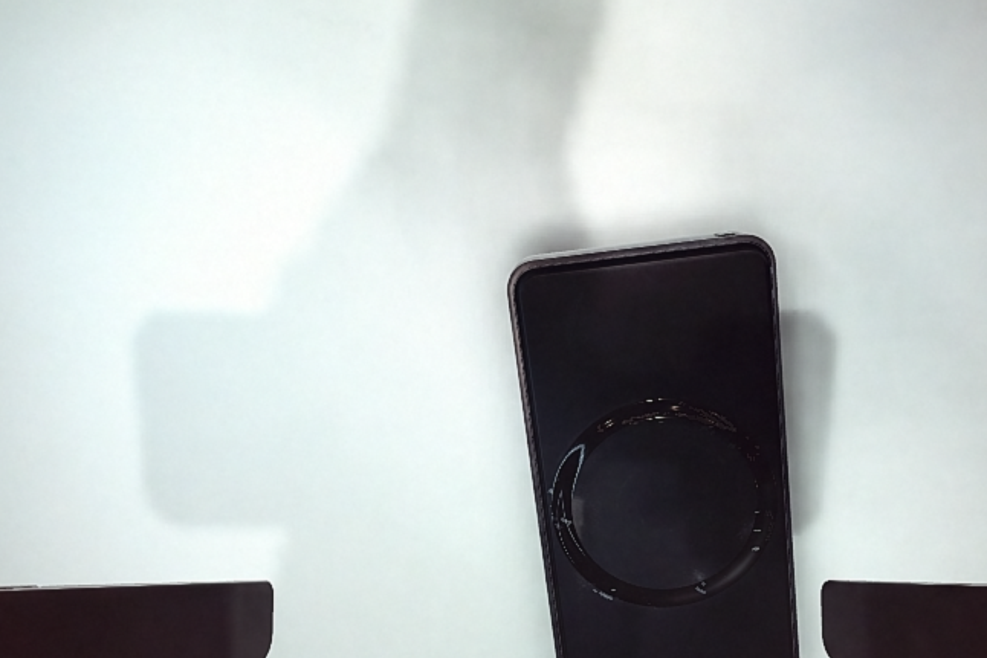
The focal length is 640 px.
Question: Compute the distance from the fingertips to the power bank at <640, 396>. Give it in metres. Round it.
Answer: 0.08

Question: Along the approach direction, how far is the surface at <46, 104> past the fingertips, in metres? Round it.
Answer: 0.07

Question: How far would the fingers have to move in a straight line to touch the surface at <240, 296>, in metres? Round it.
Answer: 0.13

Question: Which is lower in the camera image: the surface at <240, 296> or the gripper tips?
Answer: the gripper tips

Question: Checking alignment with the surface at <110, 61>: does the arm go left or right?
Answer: left

